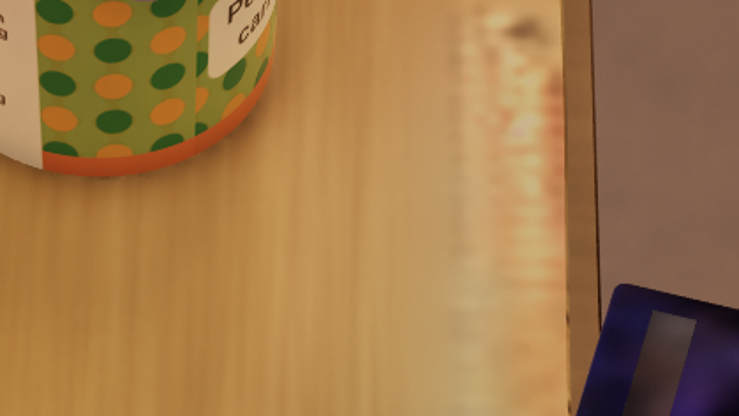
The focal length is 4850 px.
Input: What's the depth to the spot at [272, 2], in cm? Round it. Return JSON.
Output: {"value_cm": 82}
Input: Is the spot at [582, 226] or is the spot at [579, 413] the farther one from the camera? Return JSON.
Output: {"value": "spot at [582, 226]"}
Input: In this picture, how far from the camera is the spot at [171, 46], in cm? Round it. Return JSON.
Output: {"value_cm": 80}
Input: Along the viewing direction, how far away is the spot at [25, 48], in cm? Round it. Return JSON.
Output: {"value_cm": 80}
